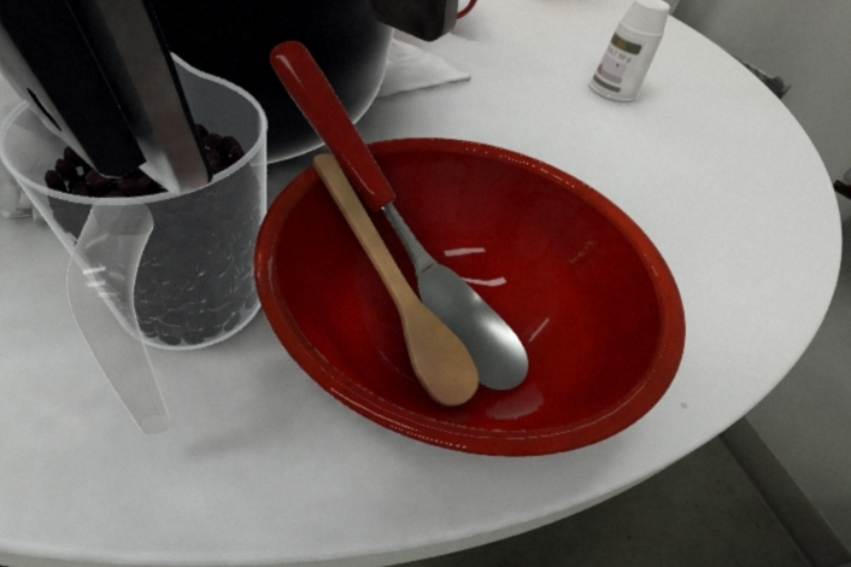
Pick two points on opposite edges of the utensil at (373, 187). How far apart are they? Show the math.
Actual span ≈ 17.7 cm
Opposite edges: (273, 49), (516, 385)
Span in the image = √((516 − 273)² + (385 − 49)²) = 415 px
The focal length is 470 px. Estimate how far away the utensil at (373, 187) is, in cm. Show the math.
Distance = focal length × actual span ÷ span in the image = 470 × 17.7 ÷ 415 = 20.0 cm
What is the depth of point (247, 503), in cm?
16.8
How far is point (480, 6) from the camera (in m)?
0.525
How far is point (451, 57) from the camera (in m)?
0.430
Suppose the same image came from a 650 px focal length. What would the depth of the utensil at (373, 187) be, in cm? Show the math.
Distance = focal length × actual span ÷ span in the image = 650 × 17.7 ÷ 415 = 27.7 cm
